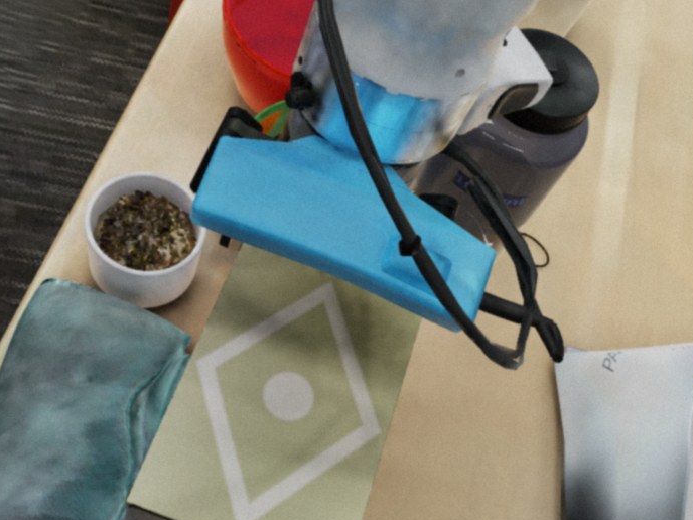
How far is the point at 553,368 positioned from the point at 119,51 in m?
1.514

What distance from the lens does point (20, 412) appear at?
55.1 centimetres

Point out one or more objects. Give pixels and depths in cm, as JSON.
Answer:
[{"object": "silver-white bag", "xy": [646, 416], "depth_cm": 61.2}, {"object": "box", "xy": [284, 430], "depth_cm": 45.3}, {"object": "small white bowl", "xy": [180, 278], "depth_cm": 61.0}, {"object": "teal cloth", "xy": [66, 517], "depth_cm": 52.4}]

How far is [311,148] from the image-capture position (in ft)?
1.367

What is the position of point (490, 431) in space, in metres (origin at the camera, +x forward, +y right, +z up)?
(0.657, 0.101, -0.121)

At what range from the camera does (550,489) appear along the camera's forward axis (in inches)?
25.50

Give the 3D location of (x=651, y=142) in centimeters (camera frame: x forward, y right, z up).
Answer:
(83.6, 27.4, 10.7)

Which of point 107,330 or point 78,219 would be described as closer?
point 107,330

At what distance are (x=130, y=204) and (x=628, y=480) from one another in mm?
375

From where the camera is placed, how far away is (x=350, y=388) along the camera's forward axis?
1.554ft

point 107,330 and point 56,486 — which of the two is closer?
point 56,486

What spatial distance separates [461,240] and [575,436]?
291mm

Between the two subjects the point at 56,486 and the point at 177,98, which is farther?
the point at 177,98

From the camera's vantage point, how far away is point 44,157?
5.858ft

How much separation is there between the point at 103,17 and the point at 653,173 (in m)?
1.497

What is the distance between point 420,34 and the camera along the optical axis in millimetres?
362

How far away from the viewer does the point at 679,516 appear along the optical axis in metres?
0.547

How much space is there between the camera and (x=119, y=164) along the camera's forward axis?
68.4 cm
